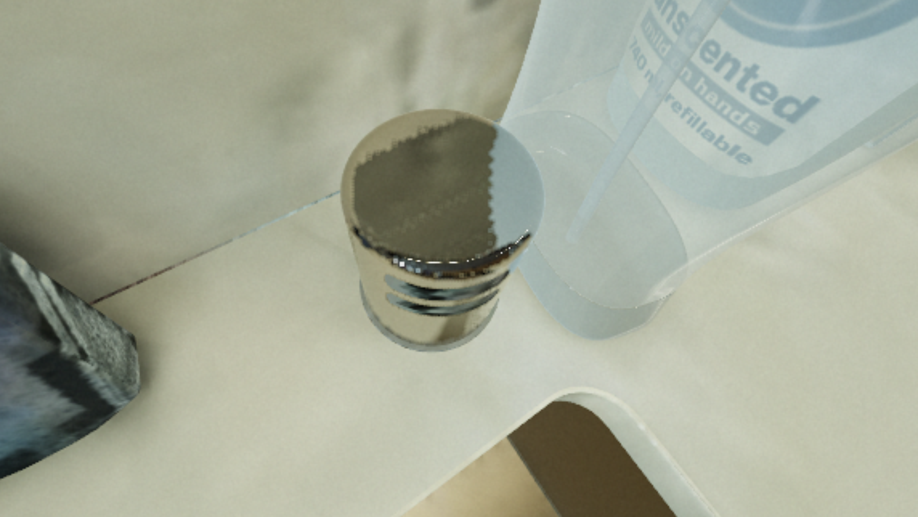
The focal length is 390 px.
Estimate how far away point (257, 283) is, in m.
0.125
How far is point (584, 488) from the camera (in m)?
0.185
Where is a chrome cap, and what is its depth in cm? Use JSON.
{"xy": [427, 265], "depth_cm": 7.0}
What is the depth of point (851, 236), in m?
0.146
